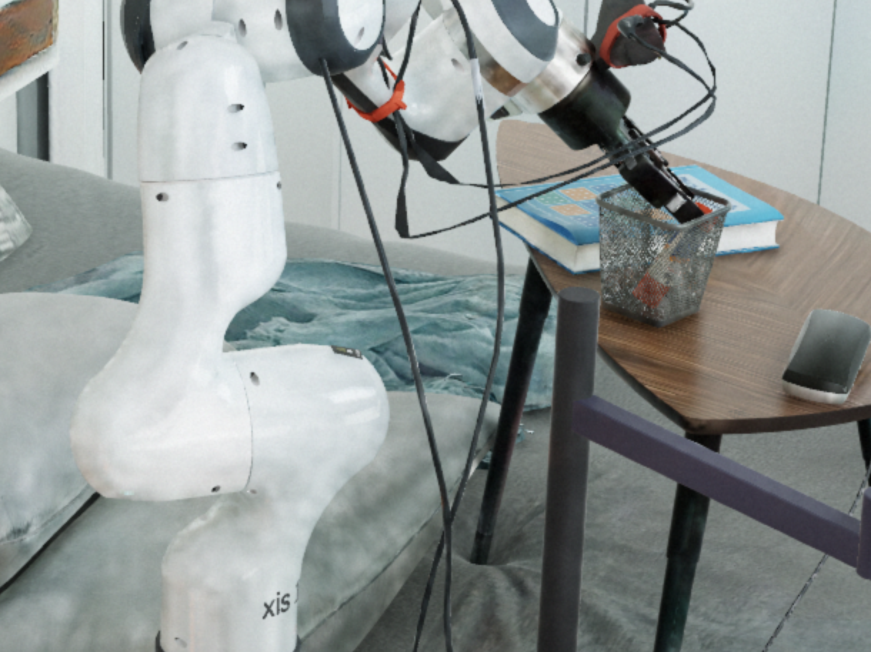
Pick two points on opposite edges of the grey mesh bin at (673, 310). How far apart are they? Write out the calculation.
Actual span ≈ 10.7 cm
Edges: (599, 233), (710, 269)
Apparent span = √((710 - 599)² + (269 - 233)²) = 117 px
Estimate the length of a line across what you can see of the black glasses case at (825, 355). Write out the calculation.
Actual span ≈ 6.3 cm
Edges: (794, 343), (859, 370)
Apparent span = √((859 - 794)² + (370 - 343)²) = 70 px
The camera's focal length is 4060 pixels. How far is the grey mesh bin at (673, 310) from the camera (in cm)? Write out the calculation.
Distance from the camera = focal length × actual span / apparent span = 4060 × 10.7 / 117 = 371.3 cm
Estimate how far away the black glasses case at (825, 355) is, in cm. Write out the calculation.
Distance from the camera = focal length × actual span / apparent span = 4060 × 6.3 / 70 = 365.4 cm
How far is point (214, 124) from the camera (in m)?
3.107
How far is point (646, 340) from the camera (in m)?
3.701
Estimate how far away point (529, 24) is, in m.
3.507
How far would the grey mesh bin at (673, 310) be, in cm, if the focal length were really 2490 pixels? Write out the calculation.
Distance from the camera = focal length × actual span / apparent span = 2490 × 10.7 / 117 = 227.7 cm
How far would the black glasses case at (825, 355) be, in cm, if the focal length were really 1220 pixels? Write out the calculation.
Distance from the camera = focal length × actual span / apparent span = 1220 × 6.3 / 70 = 109.8 cm
